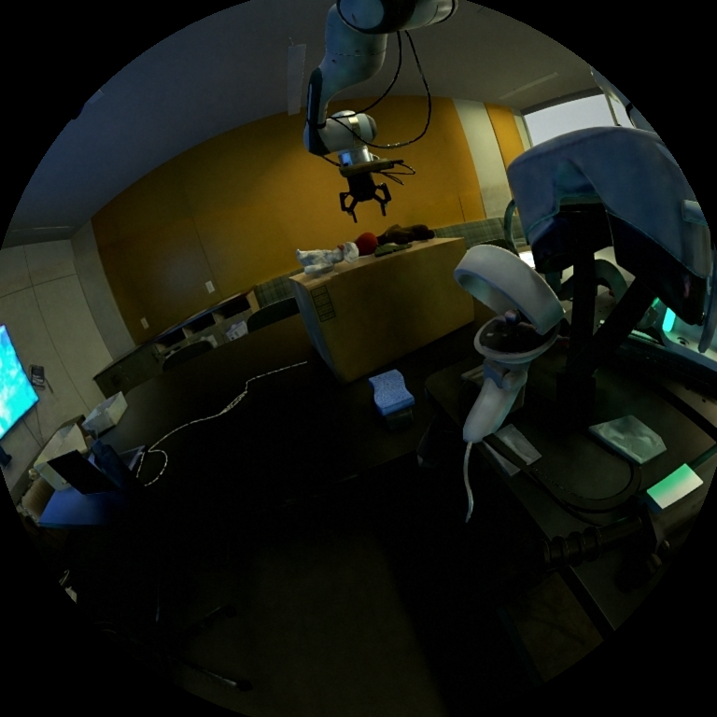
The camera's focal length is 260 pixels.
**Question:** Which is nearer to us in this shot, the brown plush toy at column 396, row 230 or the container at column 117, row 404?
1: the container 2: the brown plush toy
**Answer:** 2

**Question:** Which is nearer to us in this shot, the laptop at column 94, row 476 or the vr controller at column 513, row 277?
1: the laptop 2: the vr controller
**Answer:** 2

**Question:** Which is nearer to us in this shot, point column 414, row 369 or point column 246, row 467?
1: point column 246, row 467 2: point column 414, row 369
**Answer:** 1

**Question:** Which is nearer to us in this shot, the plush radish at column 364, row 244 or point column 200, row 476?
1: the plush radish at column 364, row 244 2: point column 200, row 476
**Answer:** 2

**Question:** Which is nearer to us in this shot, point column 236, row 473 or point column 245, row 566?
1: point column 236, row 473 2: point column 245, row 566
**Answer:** 1

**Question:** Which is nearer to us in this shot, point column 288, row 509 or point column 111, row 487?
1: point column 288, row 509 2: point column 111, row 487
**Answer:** 2

